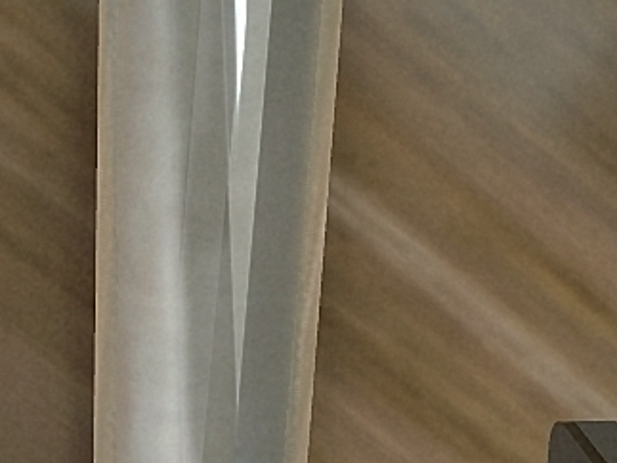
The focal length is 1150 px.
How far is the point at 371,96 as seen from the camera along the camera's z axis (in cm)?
24.7

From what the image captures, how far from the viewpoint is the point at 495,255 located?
10.16 inches

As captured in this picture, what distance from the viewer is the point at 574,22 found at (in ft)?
0.813

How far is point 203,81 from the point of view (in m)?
0.198

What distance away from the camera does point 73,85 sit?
240mm

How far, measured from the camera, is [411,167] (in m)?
0.252

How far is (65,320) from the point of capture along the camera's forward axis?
0.252 m

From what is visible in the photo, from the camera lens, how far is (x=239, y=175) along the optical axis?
0.203 meters

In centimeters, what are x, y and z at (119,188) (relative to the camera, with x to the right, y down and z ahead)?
(-3.5, -0.8, 20.9)

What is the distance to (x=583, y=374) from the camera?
26.7 centimetres
